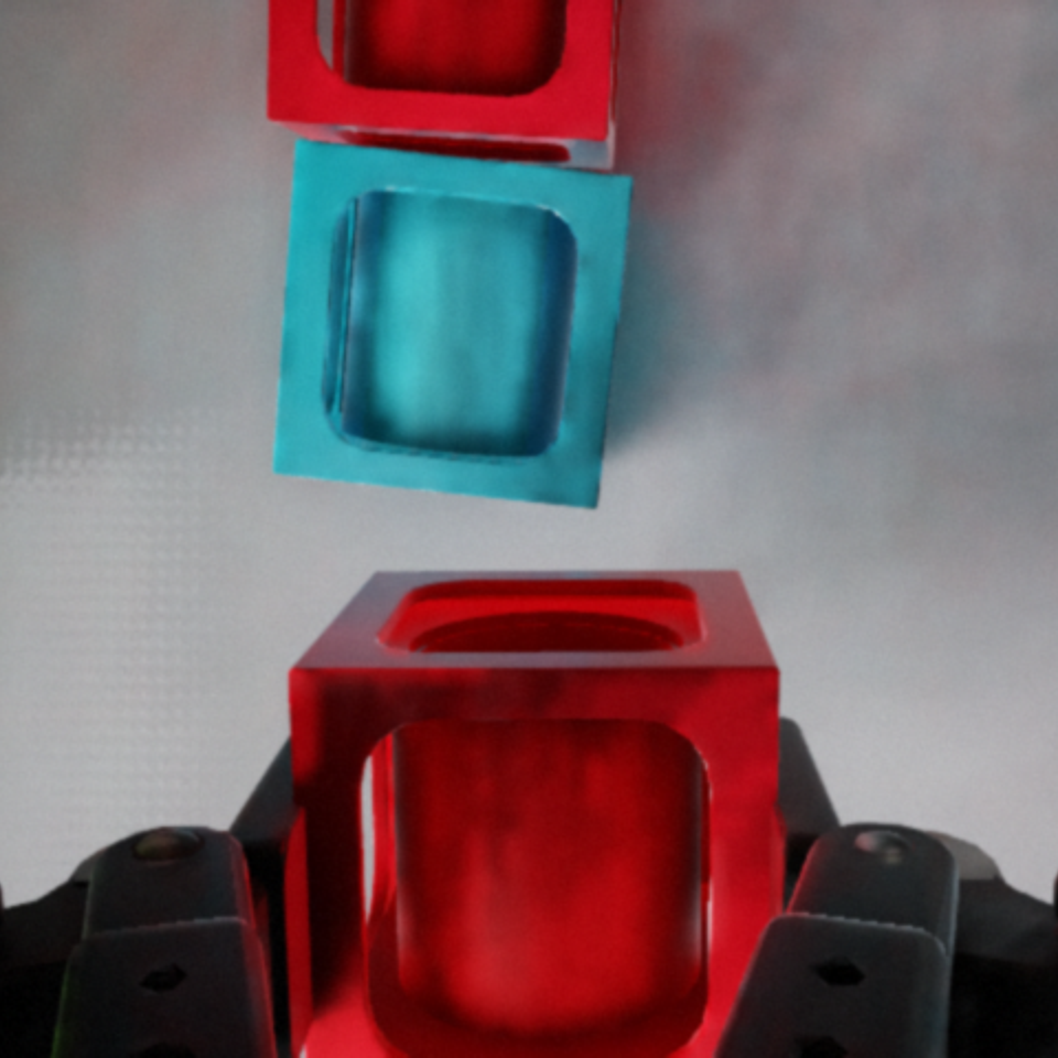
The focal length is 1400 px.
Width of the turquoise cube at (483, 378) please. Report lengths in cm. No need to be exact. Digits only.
4

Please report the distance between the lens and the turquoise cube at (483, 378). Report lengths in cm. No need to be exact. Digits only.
19

